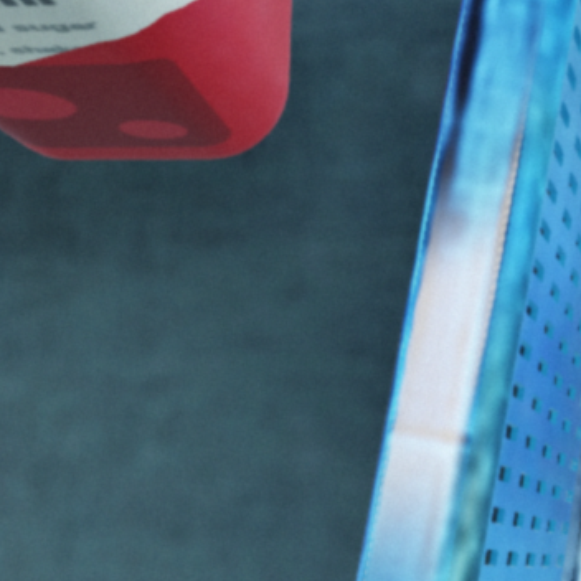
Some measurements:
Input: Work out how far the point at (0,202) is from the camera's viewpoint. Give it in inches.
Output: 13.7 inches
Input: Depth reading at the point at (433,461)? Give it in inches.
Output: 8.3 inches
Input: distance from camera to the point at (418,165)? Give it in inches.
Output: 12.9 inches
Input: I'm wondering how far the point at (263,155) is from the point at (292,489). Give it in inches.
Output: 3.6 inches
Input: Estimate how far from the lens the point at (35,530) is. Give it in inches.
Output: 13.0 inches
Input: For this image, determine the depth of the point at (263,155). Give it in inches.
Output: 13.3 inches
